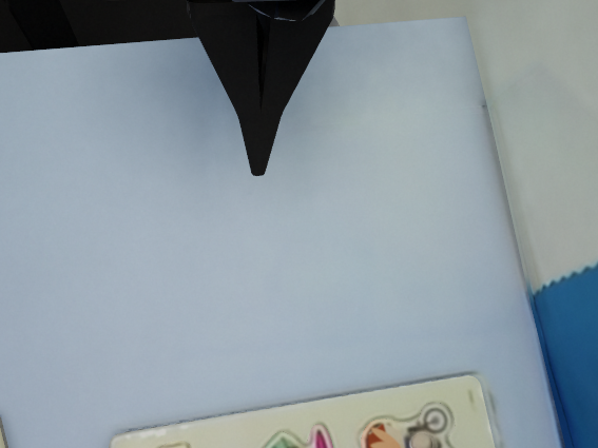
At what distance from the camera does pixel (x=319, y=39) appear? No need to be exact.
18 cm
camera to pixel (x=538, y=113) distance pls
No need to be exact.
35 cm
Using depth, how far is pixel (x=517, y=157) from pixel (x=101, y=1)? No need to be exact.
79 cm
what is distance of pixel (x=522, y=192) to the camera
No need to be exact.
37 cm
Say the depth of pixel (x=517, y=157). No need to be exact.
37 cm
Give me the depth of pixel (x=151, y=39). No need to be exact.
92 cm
